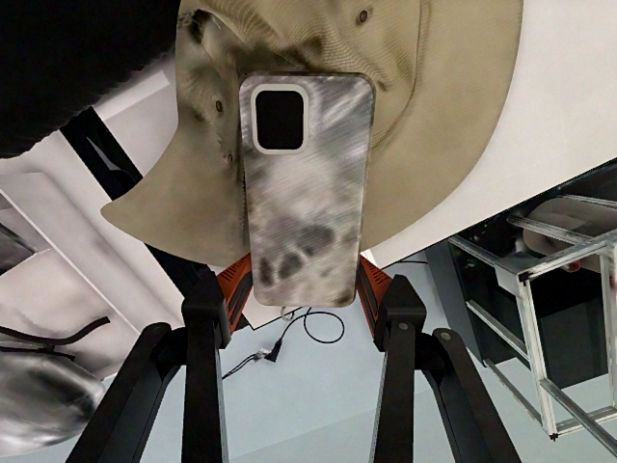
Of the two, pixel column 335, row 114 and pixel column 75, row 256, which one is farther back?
pixel column 75, row 256
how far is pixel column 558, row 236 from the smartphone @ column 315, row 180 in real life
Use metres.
0.742
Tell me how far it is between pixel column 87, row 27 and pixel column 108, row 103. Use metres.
0.063
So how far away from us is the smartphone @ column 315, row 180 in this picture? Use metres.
0.157
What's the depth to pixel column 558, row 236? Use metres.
0.585
